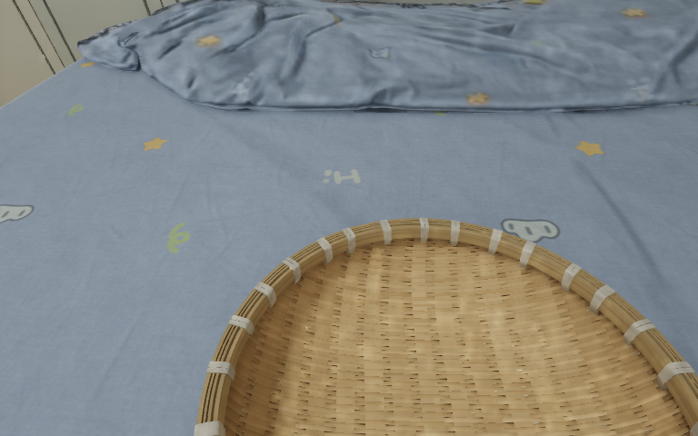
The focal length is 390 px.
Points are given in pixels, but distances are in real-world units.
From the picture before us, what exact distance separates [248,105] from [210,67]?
0.396 ft

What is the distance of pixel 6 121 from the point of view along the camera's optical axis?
664mm

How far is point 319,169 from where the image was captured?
0.511m

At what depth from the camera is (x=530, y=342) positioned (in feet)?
1.001

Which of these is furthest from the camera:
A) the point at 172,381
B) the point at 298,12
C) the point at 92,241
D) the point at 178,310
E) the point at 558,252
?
the point at 298,12

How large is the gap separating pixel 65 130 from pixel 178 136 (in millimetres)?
199

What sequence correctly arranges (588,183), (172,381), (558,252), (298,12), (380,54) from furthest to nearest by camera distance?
(298,12), (380,54), (588,183), (558,252), (172,381)

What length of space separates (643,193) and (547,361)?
10.84 inches

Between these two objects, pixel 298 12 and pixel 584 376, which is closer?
pixel 584 376

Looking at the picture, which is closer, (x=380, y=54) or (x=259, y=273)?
(x=259, y=273)

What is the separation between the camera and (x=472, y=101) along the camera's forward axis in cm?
59.9

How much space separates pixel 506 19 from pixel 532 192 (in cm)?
46.2

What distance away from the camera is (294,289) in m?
0.301

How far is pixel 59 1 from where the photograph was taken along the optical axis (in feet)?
3.670

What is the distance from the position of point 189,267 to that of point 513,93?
522 mm

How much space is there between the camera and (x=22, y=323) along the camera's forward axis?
1.165ft

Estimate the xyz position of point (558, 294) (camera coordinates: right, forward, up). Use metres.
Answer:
(0.161, 0.301, -0.059)

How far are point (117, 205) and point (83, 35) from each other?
1.024m

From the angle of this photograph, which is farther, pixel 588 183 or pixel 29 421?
pixel 588 183

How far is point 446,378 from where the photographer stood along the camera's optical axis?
29.7 centimetres

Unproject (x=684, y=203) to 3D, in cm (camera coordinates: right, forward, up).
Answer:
(36.6, 42.8, 1.5)

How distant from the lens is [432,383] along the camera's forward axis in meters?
0.292

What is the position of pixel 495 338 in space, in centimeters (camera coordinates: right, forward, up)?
(11.7, 31.3, -9.6)
